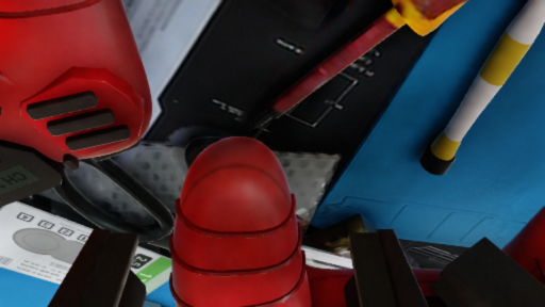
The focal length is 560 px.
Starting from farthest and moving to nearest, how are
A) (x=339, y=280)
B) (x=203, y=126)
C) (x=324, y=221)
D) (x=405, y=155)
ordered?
(x=324, y=221) > (x=405, y=155) > (x=203, y=126) > (x=339, y=280)

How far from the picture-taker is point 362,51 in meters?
0.22

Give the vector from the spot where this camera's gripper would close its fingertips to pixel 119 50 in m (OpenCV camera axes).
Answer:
(-0.040, -0.060, 0.017)

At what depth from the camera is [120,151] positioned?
21.2 centimetres

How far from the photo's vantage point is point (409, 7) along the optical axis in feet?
0.66

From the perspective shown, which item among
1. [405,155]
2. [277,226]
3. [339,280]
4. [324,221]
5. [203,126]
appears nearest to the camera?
[277,226]

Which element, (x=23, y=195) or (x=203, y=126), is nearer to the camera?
(x=23, y=195)

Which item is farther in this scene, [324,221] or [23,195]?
[324,221]

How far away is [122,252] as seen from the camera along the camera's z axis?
143 mm

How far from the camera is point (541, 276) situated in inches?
7.53

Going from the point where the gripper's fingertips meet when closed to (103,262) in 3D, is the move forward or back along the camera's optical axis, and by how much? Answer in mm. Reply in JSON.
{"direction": "back", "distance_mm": 20}

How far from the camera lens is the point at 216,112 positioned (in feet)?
0.84

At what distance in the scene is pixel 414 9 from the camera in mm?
201

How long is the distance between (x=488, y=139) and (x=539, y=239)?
0.333 feet

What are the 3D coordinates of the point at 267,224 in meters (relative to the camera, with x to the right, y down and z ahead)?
(-0.001, 0.020, 0.156)

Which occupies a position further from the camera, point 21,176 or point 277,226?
point 21,176

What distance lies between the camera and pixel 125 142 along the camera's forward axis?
20.0 cm

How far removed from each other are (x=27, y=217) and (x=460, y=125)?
214 millimetres

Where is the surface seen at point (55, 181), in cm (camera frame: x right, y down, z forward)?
(-8.1, 1.0, 20.9)

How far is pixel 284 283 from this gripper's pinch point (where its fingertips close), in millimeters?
16

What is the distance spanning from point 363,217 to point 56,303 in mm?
220

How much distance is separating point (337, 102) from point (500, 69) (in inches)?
2.79

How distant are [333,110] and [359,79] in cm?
2.0

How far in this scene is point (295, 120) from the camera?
265mm

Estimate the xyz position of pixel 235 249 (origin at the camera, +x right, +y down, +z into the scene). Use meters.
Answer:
(-0.010, 0.027, 0.156)

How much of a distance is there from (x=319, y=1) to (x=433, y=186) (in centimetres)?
14.5

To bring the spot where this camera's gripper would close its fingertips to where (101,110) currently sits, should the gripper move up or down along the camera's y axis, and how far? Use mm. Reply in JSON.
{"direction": "up", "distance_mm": 42}
